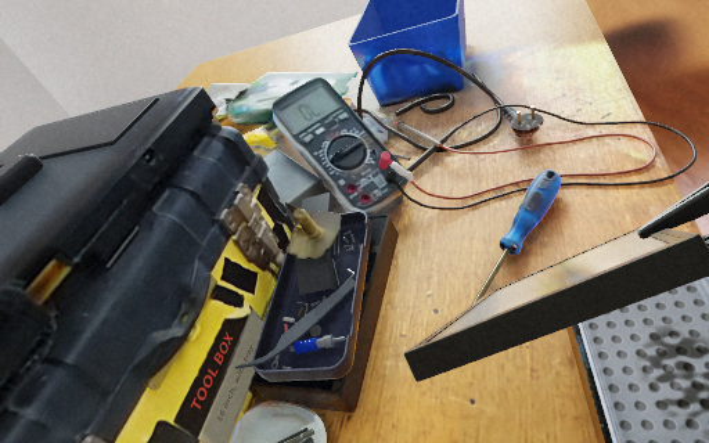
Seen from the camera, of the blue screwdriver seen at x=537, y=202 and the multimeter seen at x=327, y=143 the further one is the multimeter.
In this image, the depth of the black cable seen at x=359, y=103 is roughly 63 cm.
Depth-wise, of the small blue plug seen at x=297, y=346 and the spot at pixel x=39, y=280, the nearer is the spot at pixel x=39, y=280.
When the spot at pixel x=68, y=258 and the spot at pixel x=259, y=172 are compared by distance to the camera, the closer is the spot at pixel x=68, y=258.
